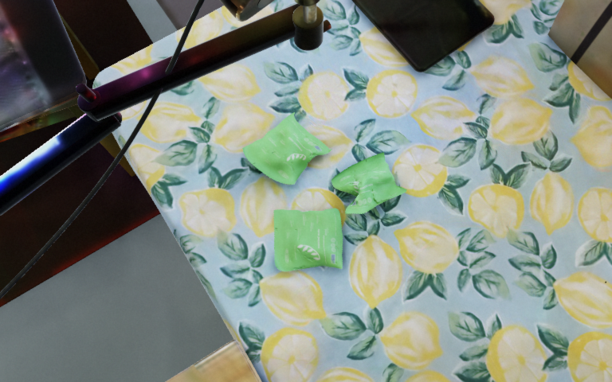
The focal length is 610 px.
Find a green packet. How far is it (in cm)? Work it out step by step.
Pixel: (303, 237)
Endpoints: (274, 240), (342, 239)
Apparent size = √((342 − 274)² + (240 − 239)²) = 68 px
Real size ≈ 9.2 cm
Depth = focal length × real size ÷ apparent size = 610 × 9.2 ÷ 68 = 82.5 cm
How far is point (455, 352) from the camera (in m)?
0.761
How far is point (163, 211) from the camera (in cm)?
85.1
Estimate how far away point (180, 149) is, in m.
0.875
